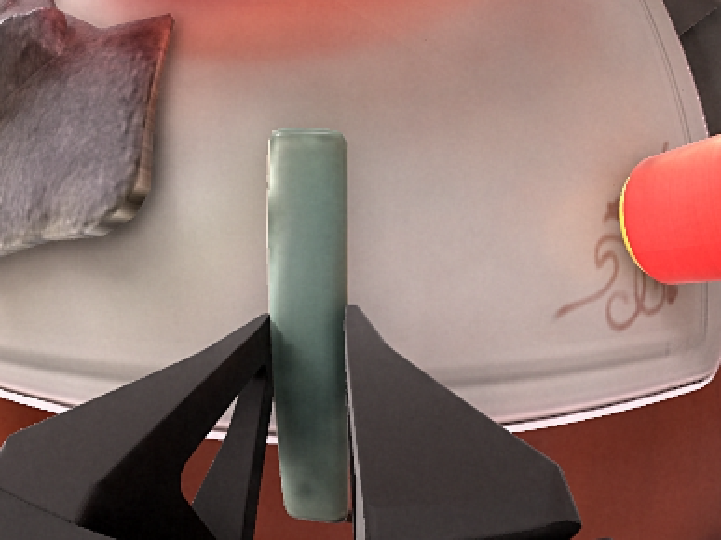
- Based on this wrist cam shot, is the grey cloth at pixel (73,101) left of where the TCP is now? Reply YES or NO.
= YES
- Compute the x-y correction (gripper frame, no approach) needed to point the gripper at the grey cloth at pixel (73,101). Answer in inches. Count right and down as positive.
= [-5.0, -2.8]
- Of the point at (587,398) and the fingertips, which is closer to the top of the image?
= the fingertips
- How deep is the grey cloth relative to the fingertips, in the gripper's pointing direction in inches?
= 3.1
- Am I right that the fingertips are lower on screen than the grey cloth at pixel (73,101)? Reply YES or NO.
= YES
